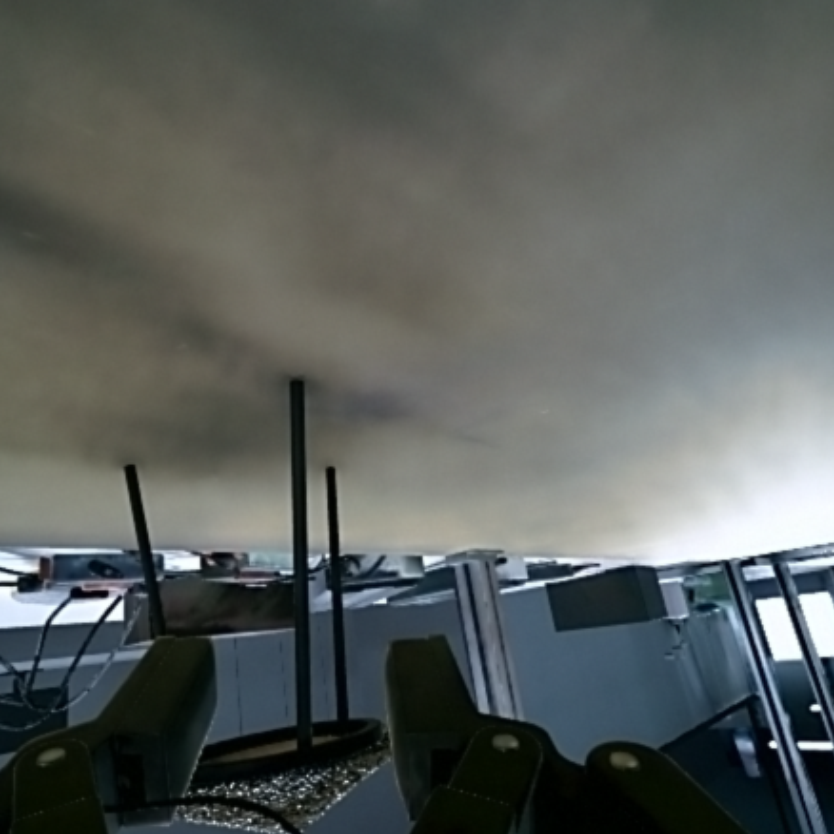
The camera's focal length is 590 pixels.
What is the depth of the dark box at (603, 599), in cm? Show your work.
Real span: about 29.7 cm
Endpoints: (550, 610), (660, 589)
Apparent span = sqrt((660 - 550)^2 + (610 - 589)^2) = 112 px
Distance = focal length * real span / apparent span = 590 * 29.7 / 112 = 156.5 cm
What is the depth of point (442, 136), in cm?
11.9
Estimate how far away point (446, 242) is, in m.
0.151
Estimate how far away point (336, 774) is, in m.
0.192
